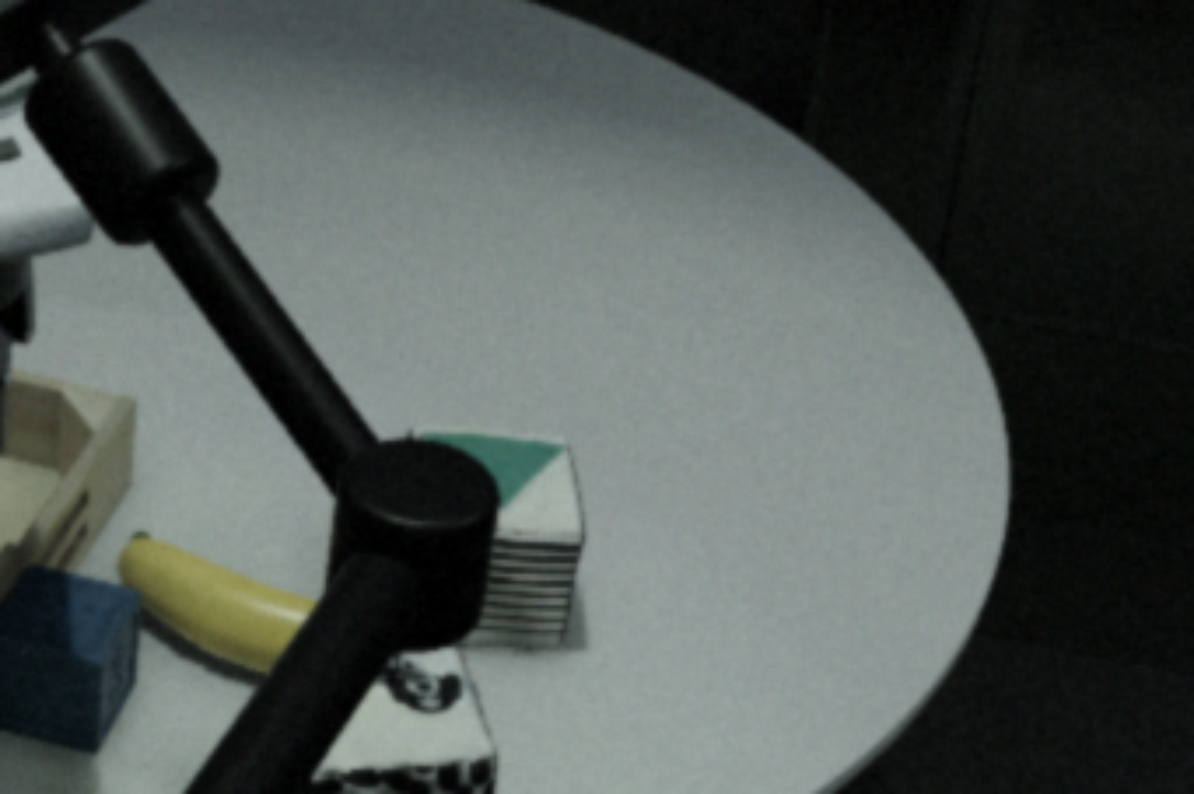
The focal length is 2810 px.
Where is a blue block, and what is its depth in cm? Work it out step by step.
Pixel: (61, 645)
Edge pixels: (40, 740), (81, 577)
Apparent size = sqrt((81 - 40)^2 + (740 - 577)^2) = 168 px
Physical size ≈ 7.4 cm
Depth = focal length * physical size / apparent size = 2810 * 7.4 / 168 = 123.8 cm
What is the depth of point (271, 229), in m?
1.62
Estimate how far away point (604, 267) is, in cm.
161.6
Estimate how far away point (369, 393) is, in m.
1.49
